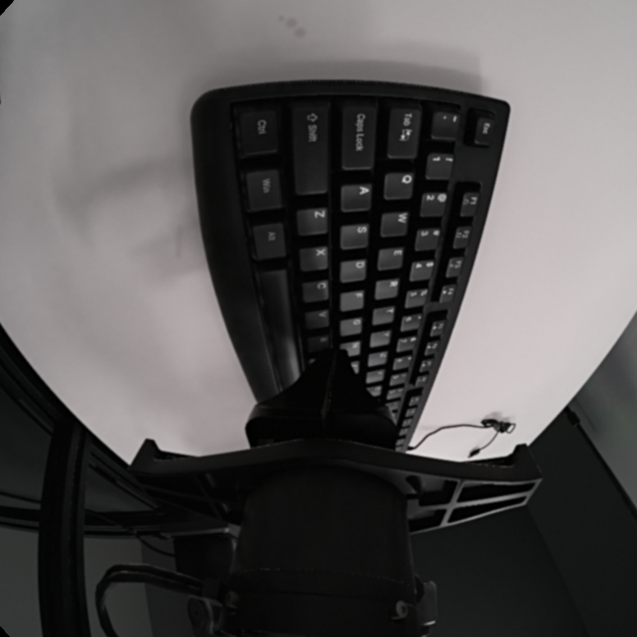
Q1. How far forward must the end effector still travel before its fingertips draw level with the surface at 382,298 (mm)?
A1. 8 mm

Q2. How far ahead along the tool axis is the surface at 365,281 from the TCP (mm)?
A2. 14 mm

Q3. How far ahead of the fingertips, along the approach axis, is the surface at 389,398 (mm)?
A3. 42 mm

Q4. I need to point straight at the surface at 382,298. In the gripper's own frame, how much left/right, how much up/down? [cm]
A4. 2.5 cm to the right, 4.1 cm up

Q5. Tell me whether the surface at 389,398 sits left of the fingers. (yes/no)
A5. no

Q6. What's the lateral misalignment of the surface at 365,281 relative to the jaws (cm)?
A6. 1.6 cm to the right

